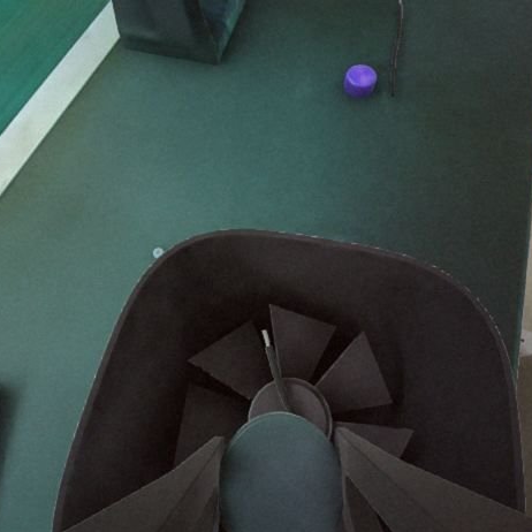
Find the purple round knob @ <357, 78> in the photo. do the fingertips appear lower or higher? Lower.
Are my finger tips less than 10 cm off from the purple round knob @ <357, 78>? No.
